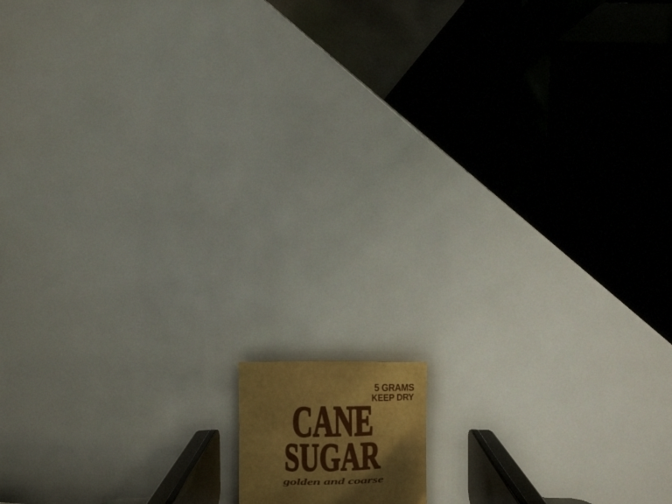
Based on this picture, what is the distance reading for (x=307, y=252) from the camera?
0.461 ft

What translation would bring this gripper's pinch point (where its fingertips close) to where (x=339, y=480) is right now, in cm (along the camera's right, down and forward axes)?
(-0.1, 1.4, 0.9)

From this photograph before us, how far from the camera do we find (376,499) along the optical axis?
0.142 m

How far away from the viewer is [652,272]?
1.016m

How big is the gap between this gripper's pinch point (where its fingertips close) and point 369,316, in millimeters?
41

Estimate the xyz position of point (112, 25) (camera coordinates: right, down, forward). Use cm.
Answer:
(-6.9, -7.0, 13.6)

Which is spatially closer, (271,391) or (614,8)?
(271,391)

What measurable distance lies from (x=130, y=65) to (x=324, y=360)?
0.111 m

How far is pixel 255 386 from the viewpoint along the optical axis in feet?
0.458

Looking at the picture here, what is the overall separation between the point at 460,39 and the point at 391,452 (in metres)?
1.032

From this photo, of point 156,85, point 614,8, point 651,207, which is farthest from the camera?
point 651,207

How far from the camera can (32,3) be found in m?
0.135

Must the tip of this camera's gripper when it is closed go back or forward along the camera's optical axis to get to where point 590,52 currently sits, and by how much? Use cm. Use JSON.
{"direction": "forward", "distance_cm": 85.5}

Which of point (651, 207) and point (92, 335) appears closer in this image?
point (92, 335)

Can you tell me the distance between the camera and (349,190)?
0.458 ft

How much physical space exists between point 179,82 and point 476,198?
101mm

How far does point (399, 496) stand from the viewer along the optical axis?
142 mm

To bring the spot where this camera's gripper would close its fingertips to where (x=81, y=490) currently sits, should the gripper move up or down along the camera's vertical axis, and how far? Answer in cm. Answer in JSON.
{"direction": "down", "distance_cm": 2.0}

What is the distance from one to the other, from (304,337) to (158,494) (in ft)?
0.204

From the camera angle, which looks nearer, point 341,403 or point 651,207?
point 341,403

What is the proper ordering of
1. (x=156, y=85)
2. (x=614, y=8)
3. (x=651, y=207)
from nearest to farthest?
(x=156, y=85), (x=614, y=8), (x=651, y=207)

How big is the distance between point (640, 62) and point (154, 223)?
120.4 centimetres

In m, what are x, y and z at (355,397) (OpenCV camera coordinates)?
(0.006, 0.046, 0.138)

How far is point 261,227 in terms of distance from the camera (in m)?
0.140

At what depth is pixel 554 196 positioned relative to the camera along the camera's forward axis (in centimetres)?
100.3

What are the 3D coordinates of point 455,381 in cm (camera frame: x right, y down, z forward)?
(3.9, 4.3, 14.4)

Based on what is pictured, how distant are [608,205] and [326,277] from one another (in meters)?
1.076
